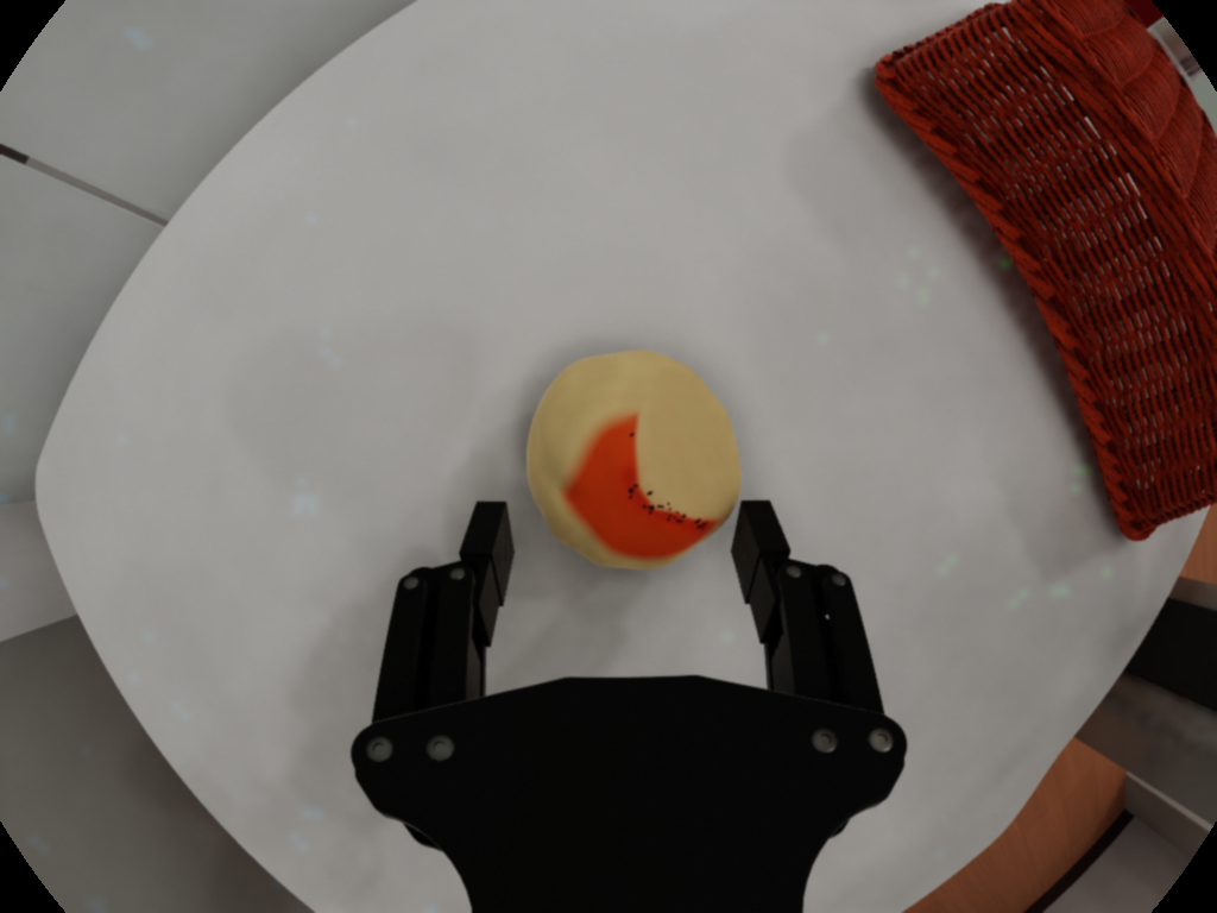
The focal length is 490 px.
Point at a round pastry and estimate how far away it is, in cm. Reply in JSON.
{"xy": [609, 427], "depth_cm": 10.9}
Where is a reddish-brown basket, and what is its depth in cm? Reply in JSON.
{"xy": [1048, 275], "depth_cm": 12.8}
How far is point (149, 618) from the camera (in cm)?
16.6
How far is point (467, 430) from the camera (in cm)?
16.1
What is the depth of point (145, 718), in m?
0.169
